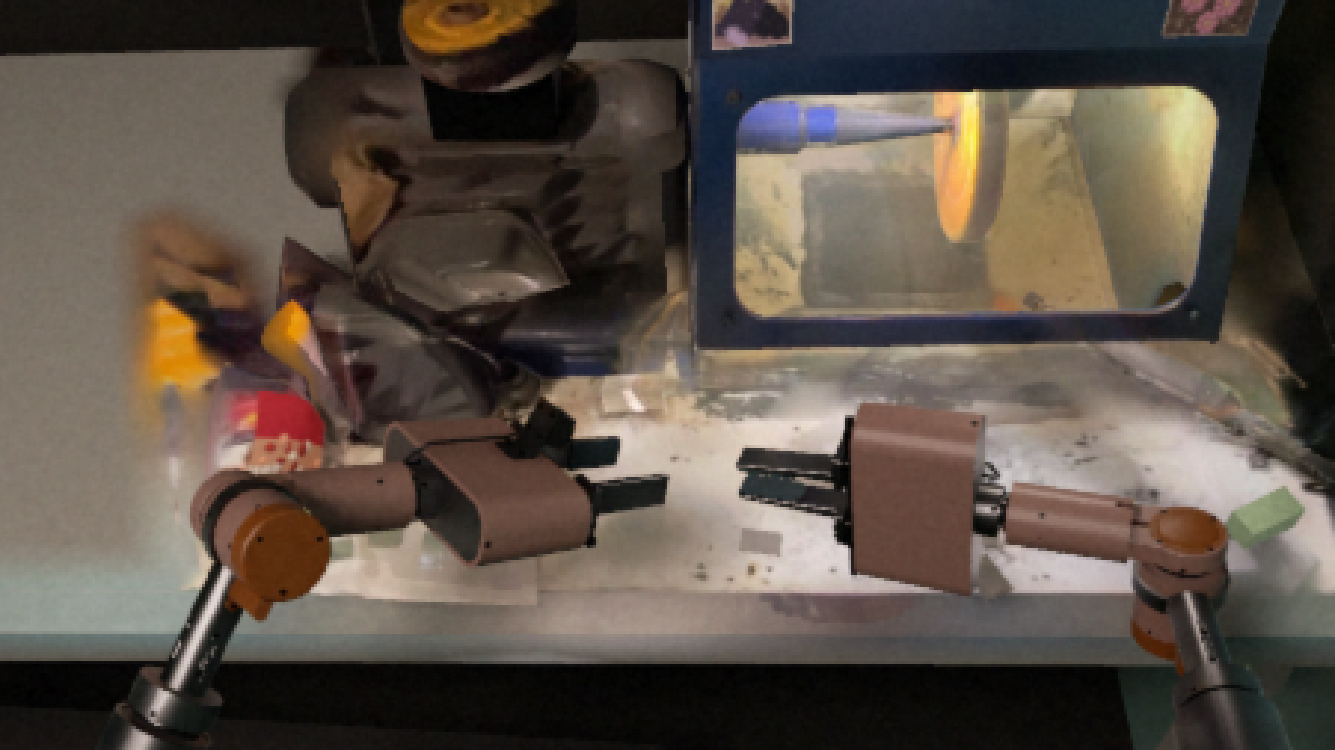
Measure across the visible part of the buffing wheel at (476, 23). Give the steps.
True span ~ 13.6 cm
Endpoints: (397, 23), (578, 23)
Span in the image = 578 - 397 = 181 px
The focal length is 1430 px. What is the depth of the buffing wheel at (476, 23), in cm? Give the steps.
Depth = focal length * true span / span in the image = 1430 * 13.6 / 181 = 107.4 cm
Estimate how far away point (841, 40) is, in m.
0.953
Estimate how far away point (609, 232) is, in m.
1.142
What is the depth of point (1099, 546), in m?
0.937
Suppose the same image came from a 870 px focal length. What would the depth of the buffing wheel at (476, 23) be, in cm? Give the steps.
Depth = focal length * true span / span in the image = 870 * 13.6 / 181 = 65.4 cm
